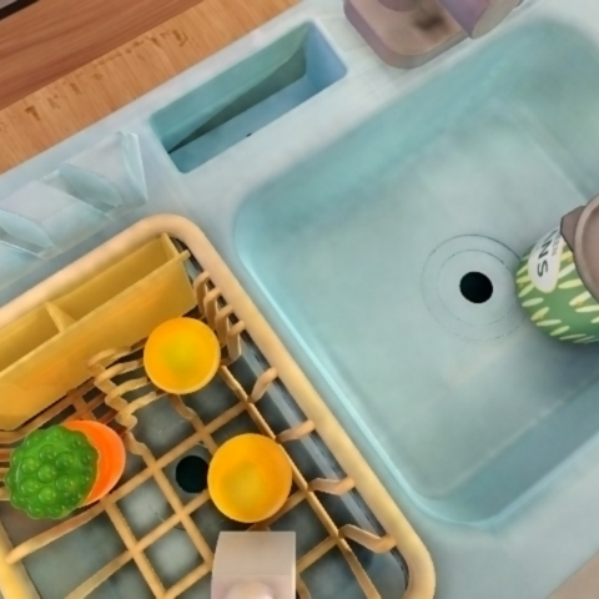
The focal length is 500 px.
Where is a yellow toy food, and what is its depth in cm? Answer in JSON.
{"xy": [263, 488], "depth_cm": 19.8}
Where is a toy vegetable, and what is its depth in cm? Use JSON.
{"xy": [63, 458], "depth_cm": 17.6}
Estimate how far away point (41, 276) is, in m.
0.205
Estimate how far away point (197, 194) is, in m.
0.216
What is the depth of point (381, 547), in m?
0.180
